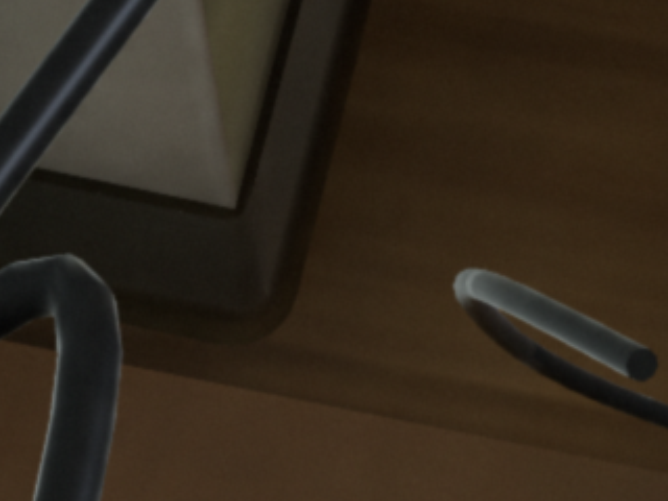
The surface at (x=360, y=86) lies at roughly 1.7 m from the camera.
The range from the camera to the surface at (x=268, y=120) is 1.6 m.
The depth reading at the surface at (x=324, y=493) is 1.6 m.
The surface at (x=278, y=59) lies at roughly 1.6 m from the camera.
